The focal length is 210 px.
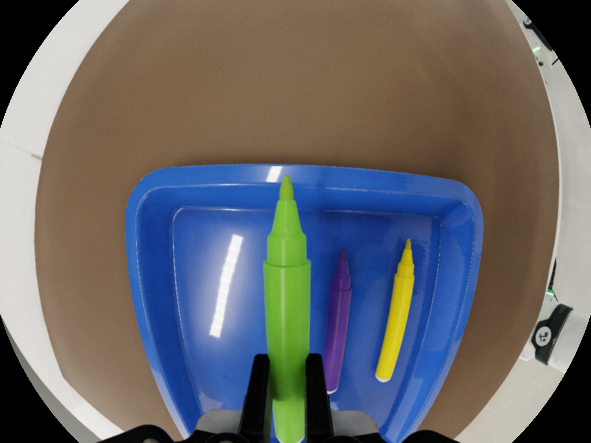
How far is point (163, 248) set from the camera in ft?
0.46

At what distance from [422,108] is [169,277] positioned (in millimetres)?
254

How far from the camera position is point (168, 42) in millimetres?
143

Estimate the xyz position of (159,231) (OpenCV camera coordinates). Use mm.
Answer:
(-101, 7, 136)

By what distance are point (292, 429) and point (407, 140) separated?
0.20 meters

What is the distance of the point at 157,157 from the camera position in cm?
14.7

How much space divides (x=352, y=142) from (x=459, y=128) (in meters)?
0.12

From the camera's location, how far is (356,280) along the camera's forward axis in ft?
0.48

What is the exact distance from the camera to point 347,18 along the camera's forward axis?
143 millimetres

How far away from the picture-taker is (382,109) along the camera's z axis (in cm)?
14.6

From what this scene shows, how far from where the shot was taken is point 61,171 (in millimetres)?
146

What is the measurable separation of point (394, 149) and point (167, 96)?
201 millimetres

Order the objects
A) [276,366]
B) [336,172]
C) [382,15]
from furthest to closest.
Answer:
1. [382,15]
2. [336,172]
3. [276,366]

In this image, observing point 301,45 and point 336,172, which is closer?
point 336,172

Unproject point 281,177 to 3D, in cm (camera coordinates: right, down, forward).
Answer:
(-0.8, -2.4, 11.7)

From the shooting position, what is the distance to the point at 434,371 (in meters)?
0.13

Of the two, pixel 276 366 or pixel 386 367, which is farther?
pixel 386 367
